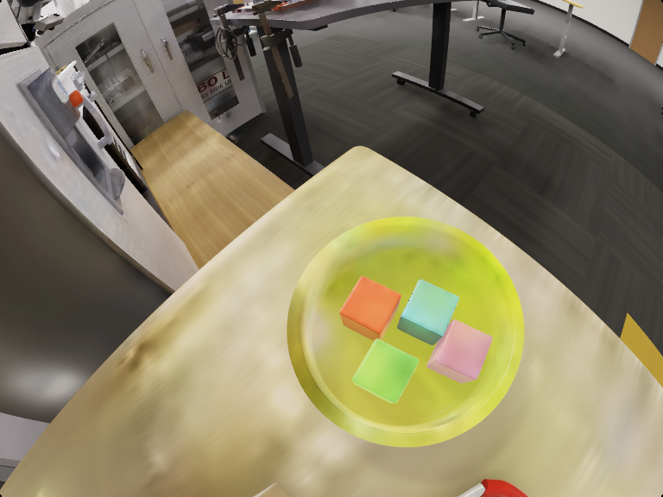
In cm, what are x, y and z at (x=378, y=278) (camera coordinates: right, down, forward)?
(3.1, 2.0, 18.6)

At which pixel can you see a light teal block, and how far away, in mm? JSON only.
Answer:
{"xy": [438, 310], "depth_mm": 144}

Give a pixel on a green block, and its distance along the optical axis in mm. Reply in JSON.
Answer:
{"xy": [386, 366], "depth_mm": 132}

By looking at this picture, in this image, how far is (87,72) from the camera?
28.58 inches

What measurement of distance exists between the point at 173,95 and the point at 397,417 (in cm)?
154.2

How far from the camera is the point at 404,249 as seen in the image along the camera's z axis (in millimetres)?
187

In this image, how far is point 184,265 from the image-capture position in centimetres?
43.8

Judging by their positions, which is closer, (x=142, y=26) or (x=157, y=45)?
(x=142, y=26)

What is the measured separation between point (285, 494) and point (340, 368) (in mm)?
85

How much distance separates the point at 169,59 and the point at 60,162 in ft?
4.186

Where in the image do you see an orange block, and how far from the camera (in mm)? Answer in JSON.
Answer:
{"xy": [374, 317], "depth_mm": 147}

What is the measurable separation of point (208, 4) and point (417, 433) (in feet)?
5.293

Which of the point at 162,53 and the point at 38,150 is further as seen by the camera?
the point at 162,53

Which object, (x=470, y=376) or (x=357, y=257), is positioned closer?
(x=470, y=376)

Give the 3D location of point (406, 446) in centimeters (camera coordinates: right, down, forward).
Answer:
(3.4, 9.0, 10.4)

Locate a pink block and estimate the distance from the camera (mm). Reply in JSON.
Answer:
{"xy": [452, 354], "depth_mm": 130}

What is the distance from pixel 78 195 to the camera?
6.79 inches

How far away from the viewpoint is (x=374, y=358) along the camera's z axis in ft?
0.444

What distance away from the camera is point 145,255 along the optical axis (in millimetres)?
272

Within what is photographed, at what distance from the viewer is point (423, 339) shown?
6.13 inches

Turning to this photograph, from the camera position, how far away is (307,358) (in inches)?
5.53
